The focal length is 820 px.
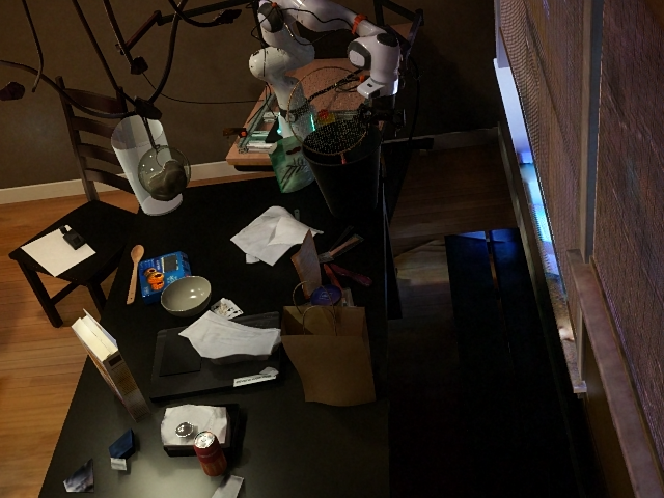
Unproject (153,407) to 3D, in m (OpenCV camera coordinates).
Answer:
(-0.516, 0.456, 2.378)

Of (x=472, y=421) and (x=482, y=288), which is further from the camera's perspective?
(x=482, y=288)

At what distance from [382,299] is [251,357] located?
0.453 meters

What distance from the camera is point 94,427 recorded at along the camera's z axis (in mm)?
2354

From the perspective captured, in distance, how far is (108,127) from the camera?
351.1 cm

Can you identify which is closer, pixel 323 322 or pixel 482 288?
pixel 323 322

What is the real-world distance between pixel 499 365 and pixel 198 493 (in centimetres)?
107.3

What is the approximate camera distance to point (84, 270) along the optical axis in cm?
344.7

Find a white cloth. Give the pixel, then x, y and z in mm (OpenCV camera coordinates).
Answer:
(211, 336), at (-359, 261, 2450)

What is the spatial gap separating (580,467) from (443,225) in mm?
1551

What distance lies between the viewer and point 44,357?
147.57 inches

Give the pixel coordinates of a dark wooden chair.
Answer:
(97, 224)

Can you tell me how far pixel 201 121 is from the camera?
4.447m

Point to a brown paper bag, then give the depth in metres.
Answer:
(341, 341), 2.101 metres

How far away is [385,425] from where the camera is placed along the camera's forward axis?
7.173 feet

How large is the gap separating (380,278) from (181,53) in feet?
6.925

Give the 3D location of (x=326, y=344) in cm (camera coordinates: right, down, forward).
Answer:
(-1.5, 24.6, 211.7)

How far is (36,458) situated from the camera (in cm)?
329.8

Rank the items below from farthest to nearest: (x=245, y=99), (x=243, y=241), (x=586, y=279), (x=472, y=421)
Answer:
1. (x=245, y=99)
2. (x=243, y=241)
3. (x=472, y=421)
4. (x=586, y=279)

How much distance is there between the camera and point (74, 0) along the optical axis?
159.6 cm

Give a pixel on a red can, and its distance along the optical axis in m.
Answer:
(215, 458), 2.105 m
